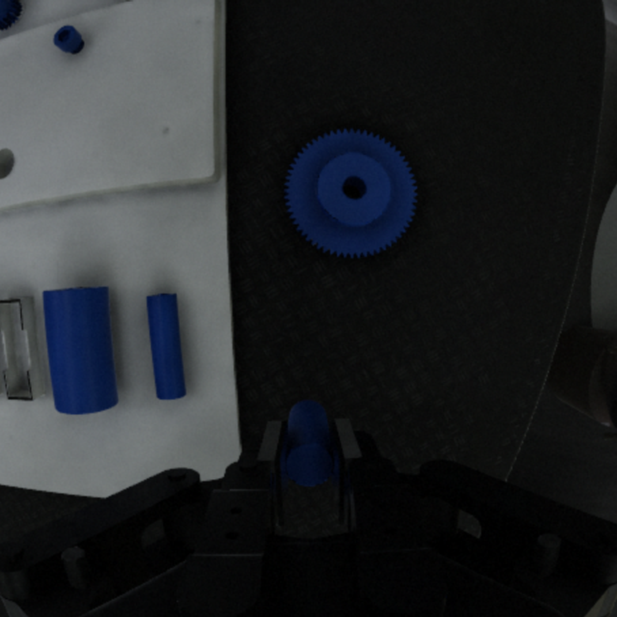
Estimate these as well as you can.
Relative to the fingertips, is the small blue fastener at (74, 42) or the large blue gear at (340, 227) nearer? the large blue gear
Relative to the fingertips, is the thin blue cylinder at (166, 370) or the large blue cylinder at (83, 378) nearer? the thin blue cylinder
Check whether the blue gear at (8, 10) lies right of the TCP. nope
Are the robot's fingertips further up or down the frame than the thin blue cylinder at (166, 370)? down
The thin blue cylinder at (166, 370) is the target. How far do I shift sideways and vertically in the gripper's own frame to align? left by 66 mm, then up by 17 mm
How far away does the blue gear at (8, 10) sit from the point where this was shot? about 177 mm
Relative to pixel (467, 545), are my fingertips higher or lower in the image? higher
